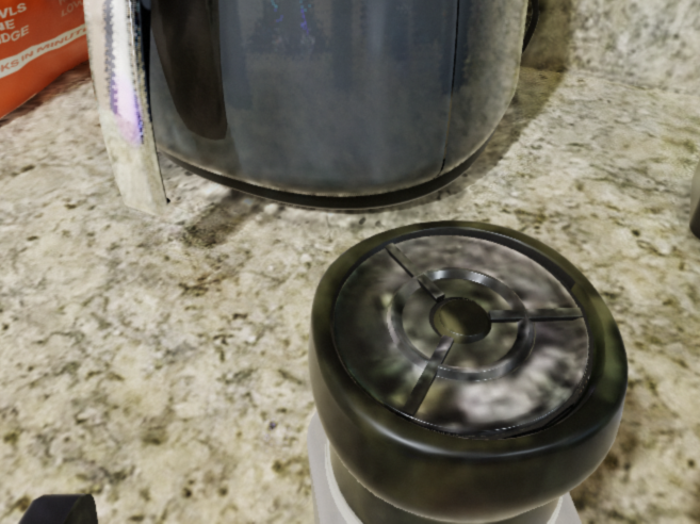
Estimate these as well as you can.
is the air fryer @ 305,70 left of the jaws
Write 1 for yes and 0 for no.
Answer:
1
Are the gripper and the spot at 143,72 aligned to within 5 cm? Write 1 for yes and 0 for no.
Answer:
0
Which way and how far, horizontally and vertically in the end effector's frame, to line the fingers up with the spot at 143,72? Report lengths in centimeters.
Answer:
10.7 cm to the left, 3.7 cm up
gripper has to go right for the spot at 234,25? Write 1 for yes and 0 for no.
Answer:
0
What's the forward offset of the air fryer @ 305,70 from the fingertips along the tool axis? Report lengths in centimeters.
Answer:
about 22.9 cm
